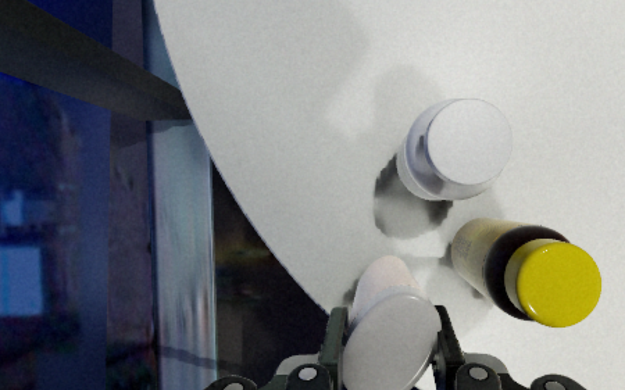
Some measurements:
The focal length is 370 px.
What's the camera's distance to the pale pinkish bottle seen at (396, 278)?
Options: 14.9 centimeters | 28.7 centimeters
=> 14.9 centimeters
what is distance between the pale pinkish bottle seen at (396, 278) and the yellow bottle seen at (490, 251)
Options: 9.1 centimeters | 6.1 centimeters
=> 6.1 centimeters
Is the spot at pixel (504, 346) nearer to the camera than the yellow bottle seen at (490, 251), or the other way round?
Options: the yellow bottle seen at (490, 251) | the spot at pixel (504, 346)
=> the yellow bottle seen at (490, 251)
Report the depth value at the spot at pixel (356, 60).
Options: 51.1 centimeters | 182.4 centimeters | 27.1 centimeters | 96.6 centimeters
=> 27.1 centimeters
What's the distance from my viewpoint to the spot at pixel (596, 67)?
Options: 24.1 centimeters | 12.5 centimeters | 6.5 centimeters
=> 24.1 centimeters
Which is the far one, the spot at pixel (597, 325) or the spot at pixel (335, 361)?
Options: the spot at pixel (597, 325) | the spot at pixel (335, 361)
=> the spot at pixel (597, 325)
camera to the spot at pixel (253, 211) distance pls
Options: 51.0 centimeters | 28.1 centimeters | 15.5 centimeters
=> 28.1 centimeters
